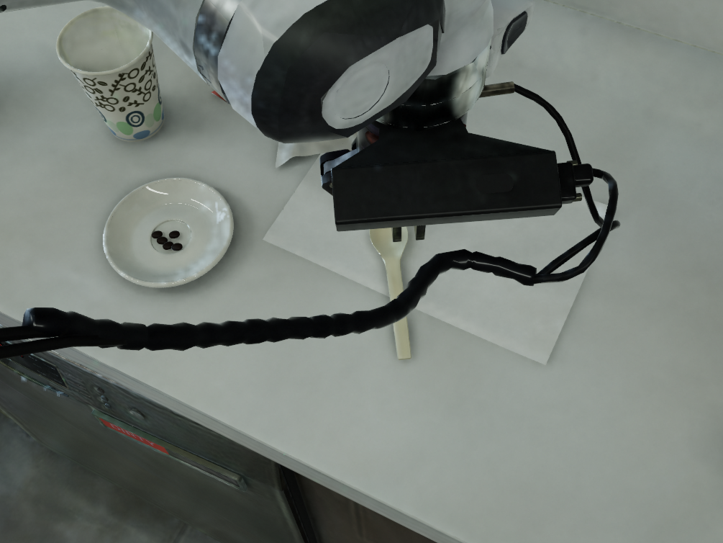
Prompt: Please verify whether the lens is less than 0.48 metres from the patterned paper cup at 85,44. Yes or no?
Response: no

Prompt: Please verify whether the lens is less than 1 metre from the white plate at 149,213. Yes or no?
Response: yes

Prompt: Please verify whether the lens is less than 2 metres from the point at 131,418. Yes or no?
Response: yes

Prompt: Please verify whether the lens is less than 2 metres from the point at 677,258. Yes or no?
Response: yes

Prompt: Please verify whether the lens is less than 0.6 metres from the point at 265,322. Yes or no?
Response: yes

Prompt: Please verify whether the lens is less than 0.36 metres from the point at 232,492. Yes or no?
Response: no

